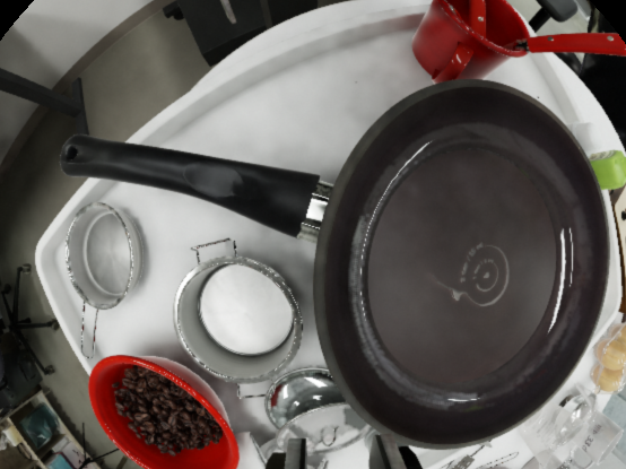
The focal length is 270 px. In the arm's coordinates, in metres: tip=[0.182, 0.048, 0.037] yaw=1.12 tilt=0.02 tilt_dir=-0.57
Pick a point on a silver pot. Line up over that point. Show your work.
Silver pot: pixel (231, 326)
Spot straight below the gripper: (328, 361)
Gap right in the image ~ -0.080 m
Gap up in the image ~ 0.001 m
Image right, in the arm's axes = (cos(yaw), sin(yaw)) = (cos(1.12), sin(1.12)) = (0.436, 0.900)
Image up, in the arm's axes = (-sin(yaw), cos(yaw)) = (-0.900, 0.436)
Move = gap right * image right + gap up * image up = -0.080 * (0.436, 0.900) + 0.001 * (-0.900, 0.436) = (-0.036, -0.072) m
Target = tip + move = (0.182, 0.048) + (-0.036, -0.072) = (0.146, -0.024) m
Length of the move = sqrt((-0.036)**2 + (-0.072)**2) = 0.080 m
Lined up to begin with (within 0.02 m)? 0.080 >= 0.02, so no
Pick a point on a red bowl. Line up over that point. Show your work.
Red bowl: pixel (207, 459)
Spot straight below the gripper: (328, 361)
Gap right in the image ~ -0.121 m
Gap up in the image ~ -0.151 m
Image right, in the arm's axes = (cos(yaw), sin(yaw)) = (cos(1.12), sin(1.12)) = (0.436, 0.900)
Image up, in the arm's axes = (-sin(yaw), cos(yaw)) = (-0.900, 0.436)
Move = gap right * image right + gap up * image up = -0.121 * (0.436, 0.900) + (-0.151) * (-0.900, 0.436) = (0.083, -0.175) m
Target = tip + move = (0.182, 0.048) + (0.083, -0.175) = (0.265, -0.127) m
Length of the move = sqrt(0.083**2 + (-0.175)**2) = 0.194 m
Lined up to begin with (within 0.02 m)? 0.194 >= 0.02, so no
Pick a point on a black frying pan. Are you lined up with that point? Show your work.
Black frying pan: pixel (505, 304)
Spot straight below the gripper: (328, 361)
Gap right in the image ~ 0.179 m
Gap up in the image ~ 0.016 m
Image right, in the arm's axes = (cos(yaw), sin(yaw)) = (cos(1.12), sin(1.12)) = (0.436, 0.900)
Image up, in the arm's axes = (-sin(yaw), cos(yaw)) = (-0.900, 0.436)
Move = gap right * image right + gap up * image up = 0.179 * (0.436, 0.900) + 0.016 * (-0.900, 0.436) = (0.064, 0.168) m
Target = tip + move = (0.182, 0.048) + (0.064, 0.168) = (0.246, 0.216) m
Length of the move = sqrt(0.064**2 + 0.168**2) = 0.180 m
Lined up (within 0.02 m)? 0.180 >= 0.02, so no
